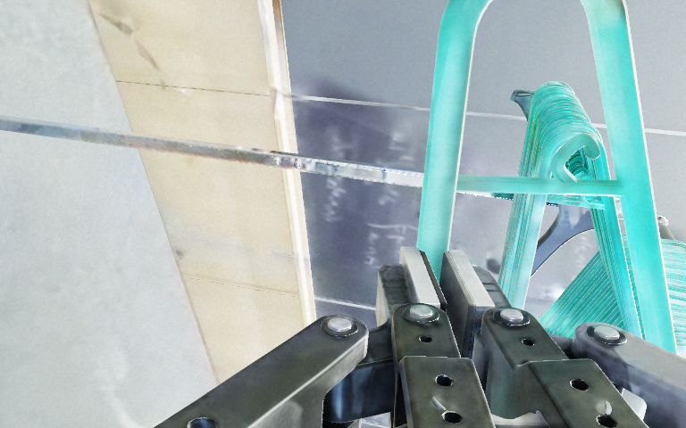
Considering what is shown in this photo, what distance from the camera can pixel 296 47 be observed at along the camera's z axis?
181.0 cm

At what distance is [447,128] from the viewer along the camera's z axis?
5.77 inches

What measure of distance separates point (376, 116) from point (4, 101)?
1115 mm

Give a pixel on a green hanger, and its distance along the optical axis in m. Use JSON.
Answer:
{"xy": [609, 38], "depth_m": 0.141}

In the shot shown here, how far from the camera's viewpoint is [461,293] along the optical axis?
0.138 m

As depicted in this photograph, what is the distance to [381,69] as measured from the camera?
5.855ft

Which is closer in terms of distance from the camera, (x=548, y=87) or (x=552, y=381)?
(x=552, y=381)

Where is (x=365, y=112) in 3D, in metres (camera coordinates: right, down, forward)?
(0.077, -0.341, 1.902)

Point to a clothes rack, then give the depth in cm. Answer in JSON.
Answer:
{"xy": [358, 168], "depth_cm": 96.8}

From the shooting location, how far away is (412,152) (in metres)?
1.959

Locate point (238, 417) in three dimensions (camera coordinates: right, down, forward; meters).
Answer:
(-0.017, 0.032, 0.090)

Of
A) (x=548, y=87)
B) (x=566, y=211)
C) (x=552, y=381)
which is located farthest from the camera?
(x=566, y=211)

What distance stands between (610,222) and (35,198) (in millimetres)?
1764

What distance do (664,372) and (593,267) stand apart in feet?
2.196

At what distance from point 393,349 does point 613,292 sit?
60.6 cm

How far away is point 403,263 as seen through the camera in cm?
15.9

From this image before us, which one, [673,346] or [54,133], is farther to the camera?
[54,133]

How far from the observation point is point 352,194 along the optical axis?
7.064 ft

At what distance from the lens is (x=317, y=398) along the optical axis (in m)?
0.103
